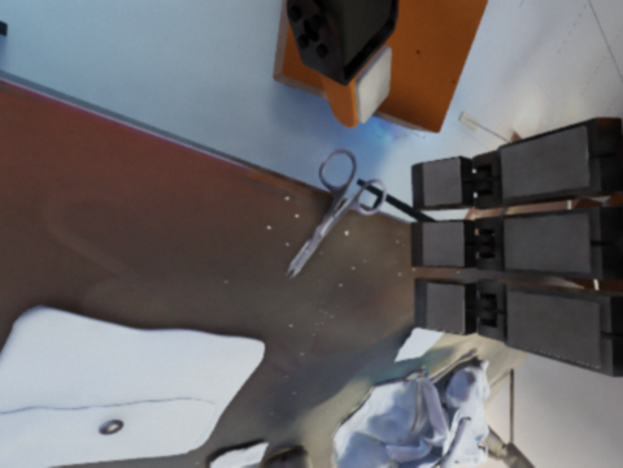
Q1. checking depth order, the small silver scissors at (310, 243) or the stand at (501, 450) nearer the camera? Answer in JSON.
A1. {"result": "small silver scissors"}

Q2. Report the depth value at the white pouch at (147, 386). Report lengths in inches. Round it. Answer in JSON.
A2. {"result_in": 7}

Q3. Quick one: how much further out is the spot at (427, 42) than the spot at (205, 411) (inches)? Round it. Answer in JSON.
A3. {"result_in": 18}

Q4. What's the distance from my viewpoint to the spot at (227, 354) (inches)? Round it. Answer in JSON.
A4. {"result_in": 8}

